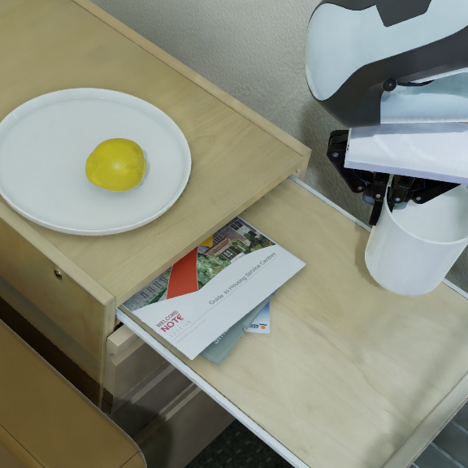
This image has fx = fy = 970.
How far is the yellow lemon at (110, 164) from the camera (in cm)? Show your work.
Physical size ~ 7.7 cm
Endpoints: (85, 164), (147, 164)
Size in the image = 147 - 85 = 62 px
Distance from the camera = focal length * physical size / size in the image = 970 * 7.7 / 62 = 120.5 cm
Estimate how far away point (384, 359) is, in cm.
114.9
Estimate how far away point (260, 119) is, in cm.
135.5
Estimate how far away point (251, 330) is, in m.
1.160
